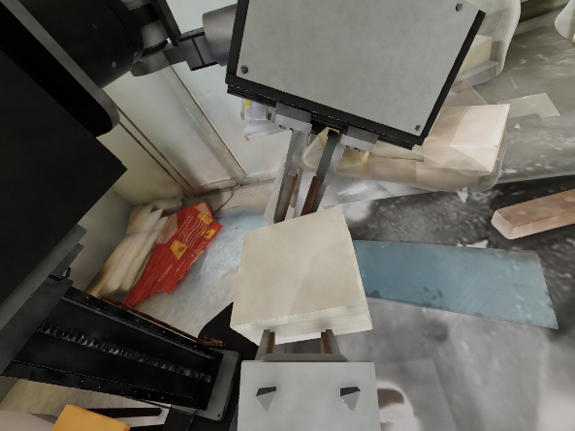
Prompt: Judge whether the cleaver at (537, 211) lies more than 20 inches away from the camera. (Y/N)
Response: N

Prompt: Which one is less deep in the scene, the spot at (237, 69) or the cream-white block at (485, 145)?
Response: The spot at (237, 69), I think.

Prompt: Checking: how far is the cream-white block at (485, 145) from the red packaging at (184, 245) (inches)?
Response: roughly 74 inches

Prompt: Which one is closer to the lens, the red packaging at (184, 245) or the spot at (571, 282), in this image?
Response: The spot at (571, 282) is nearer the lens.

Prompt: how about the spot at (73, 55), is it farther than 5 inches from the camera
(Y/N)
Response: Y

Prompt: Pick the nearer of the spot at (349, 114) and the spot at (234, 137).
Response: The spot at (349, 114), by the look of it.

